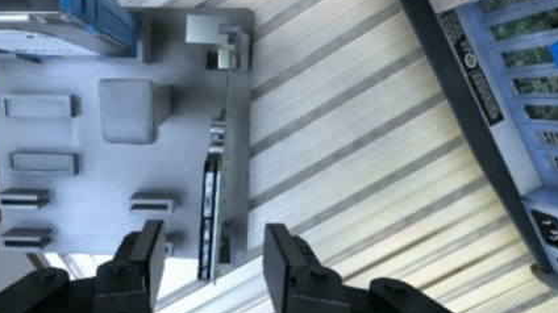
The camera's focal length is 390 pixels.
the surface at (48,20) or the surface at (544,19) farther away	The surface at (544,19).
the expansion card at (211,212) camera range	9 in.
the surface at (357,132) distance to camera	14 in.
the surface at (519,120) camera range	13 in.
